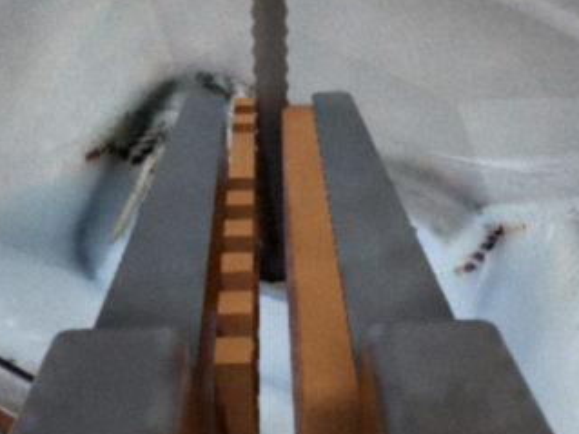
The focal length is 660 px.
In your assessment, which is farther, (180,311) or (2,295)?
(2,295)

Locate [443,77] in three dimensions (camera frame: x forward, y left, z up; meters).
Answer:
(0.125, -0.029, 0.026)

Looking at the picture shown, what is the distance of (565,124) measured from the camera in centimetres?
11.9

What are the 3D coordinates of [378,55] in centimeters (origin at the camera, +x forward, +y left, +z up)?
(12.8, -1.7, 3.1)

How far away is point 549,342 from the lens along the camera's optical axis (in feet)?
0.39

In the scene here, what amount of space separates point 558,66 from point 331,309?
8.4 centimetres

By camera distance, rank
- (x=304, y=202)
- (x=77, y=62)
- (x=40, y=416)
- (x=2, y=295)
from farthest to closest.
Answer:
(x=77, y=62) > (x=2, y=295) > (x=304, y=202) > (x=40, y=416)

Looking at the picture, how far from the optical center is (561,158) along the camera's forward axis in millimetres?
127

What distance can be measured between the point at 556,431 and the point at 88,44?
0.11 metres

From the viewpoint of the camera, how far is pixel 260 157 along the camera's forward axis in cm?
6.7

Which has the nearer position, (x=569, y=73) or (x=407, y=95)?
(x=569, y=73)

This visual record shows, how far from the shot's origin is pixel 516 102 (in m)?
0.12

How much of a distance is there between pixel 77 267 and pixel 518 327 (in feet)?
0.32

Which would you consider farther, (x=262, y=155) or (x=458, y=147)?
(x=458, y=147)

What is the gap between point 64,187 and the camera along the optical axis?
14.6 centimetres

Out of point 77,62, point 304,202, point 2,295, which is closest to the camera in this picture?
point 304,202

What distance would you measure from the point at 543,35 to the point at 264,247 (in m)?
0.06

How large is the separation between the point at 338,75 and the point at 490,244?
0.06 m

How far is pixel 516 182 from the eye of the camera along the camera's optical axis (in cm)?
14.3

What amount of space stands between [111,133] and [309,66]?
0.05 meters

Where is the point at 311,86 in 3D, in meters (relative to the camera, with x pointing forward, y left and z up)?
(0.150, -0.005, 0.029)

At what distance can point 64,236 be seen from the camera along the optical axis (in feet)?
0.50

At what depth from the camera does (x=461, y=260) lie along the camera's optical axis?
0.520 feet
